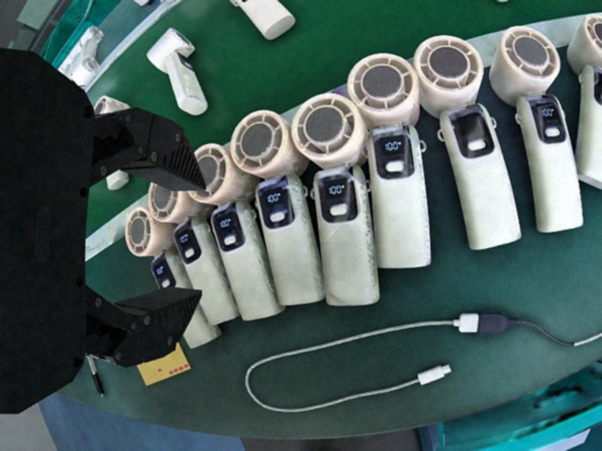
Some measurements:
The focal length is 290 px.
The white fan @ <172, 47> to the point at <394, 125>, how far? Round it.

Approx. 33 cm.

What's the range from the camera to the white fan @ <172, 47>? Round it.

Approx. 33 cm.

Work out how far the point at <534, 88> is from the camera's viewpoint. Round it.

Approx. 15 cm.

Is the camera more than 7 cm away from the point at <473, 198>? Write 1 for yes and 0 for no.

1

Q: distance between the point at <473, 198> and the point at <346, 250>? Round it.

Approx. 10 cm.

Is the point at <359, 410> less than 13 cm out from the lens? Write 1 for yes and 0 for no.

0

Does the point at <480, 257> lie farther from the camera than the point at <164, 373>? Write 1 for yes and 0 for no.

0

What's the range from the camera to the point at <346, 250>? Round it.

Approx. 21 cm.

